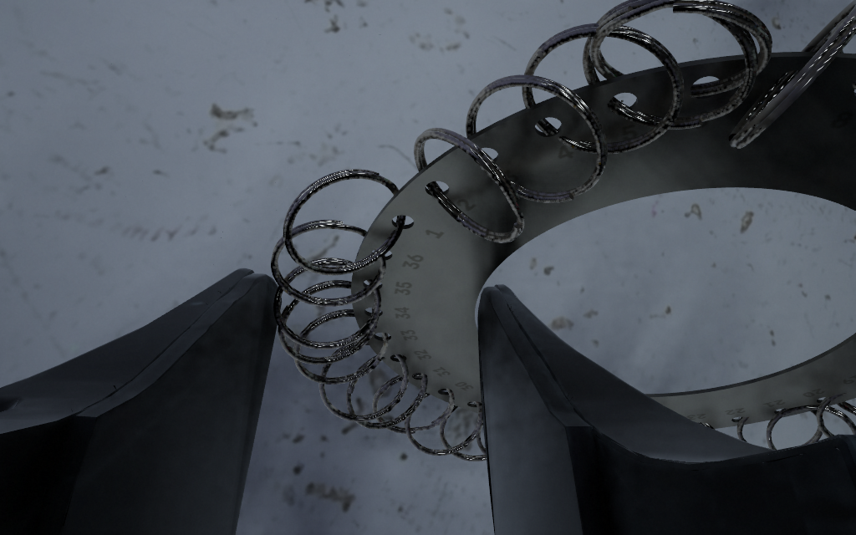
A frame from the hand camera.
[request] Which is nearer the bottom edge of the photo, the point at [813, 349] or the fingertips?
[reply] the point at [813, 349]
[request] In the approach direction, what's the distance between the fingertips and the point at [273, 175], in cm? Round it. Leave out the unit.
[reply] 8
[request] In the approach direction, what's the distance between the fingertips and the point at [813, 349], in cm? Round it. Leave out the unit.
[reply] 5
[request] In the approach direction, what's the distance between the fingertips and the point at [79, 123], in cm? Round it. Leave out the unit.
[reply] 9
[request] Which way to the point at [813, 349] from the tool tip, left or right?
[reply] right
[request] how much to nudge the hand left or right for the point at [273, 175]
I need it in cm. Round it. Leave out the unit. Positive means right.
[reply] -5
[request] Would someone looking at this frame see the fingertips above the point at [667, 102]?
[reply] no
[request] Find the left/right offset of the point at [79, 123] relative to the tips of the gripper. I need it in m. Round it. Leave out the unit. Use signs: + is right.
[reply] -0.11
